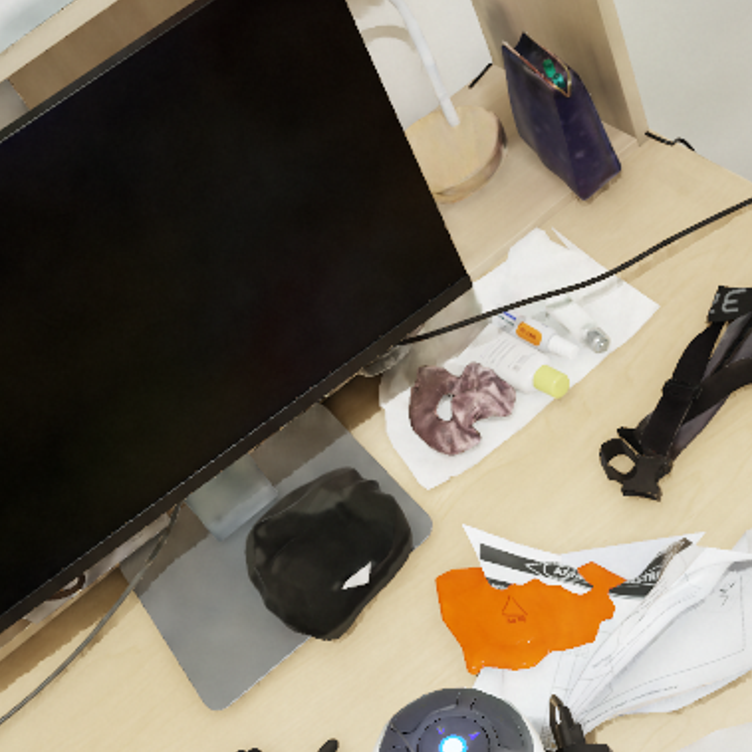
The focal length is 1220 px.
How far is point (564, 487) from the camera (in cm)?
104.9
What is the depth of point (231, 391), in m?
0.950
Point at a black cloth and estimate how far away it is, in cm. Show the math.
Position in the image: (332, 582)
Edges: (269, 612), (380, 488)
Span in pixels = √((380 - 269)² + (612 - 488)²) = 166 px
Actual span ≈ 14.0 cm
Depth = focal length · actual span / span in pixels = 1220 · 14.0 / 166 = 102.9 cm
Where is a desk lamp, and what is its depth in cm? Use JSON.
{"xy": [479, 141], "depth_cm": 133.1}
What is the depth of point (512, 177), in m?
1.314
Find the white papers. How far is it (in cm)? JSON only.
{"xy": [645, 663], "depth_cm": 88.9}
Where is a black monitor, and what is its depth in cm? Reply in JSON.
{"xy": [191, 217], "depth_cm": 85.2}
